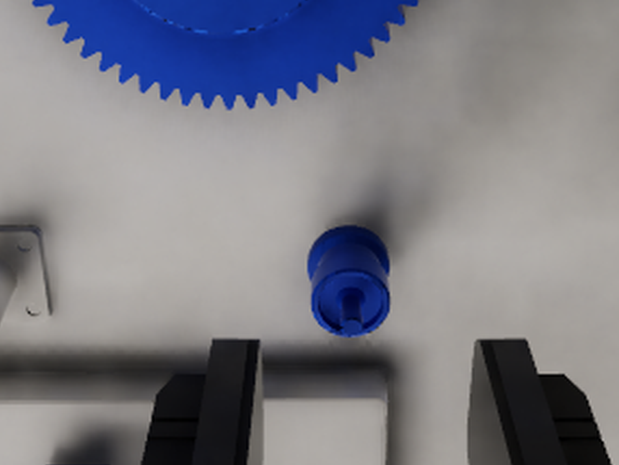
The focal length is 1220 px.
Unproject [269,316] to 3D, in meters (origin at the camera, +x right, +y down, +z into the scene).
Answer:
(-0.007, 0.015, 0.210)

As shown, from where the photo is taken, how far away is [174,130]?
0.195 meters

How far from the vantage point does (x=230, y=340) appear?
0.168 m

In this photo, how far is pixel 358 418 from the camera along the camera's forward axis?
0.689 ft

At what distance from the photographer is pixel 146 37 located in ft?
0.582

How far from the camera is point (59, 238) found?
8.00 inches

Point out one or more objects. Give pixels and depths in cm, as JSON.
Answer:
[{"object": "blue stepped cylinder", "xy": [345, 288], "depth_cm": 19.2}]

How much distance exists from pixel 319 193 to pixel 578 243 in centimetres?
4.4

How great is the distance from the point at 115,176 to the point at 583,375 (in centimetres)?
8.9

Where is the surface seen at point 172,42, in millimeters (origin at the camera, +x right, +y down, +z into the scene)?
(-20, -27, 178)

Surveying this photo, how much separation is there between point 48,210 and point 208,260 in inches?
1.08

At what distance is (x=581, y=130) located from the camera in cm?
19.5

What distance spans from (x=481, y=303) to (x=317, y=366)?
0.031 meters

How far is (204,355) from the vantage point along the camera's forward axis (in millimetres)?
214

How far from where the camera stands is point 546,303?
0.209 m
